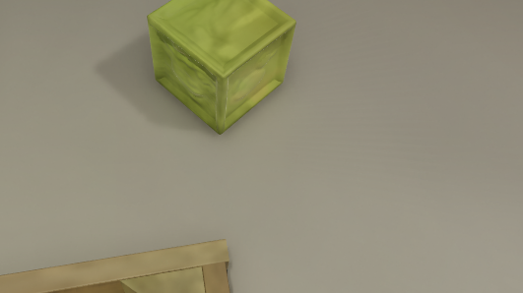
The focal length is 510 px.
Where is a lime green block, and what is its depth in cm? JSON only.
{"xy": [206, 59], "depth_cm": 24.1}
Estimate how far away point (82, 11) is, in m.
0.321
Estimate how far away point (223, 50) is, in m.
0.249
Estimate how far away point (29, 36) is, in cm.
30.5
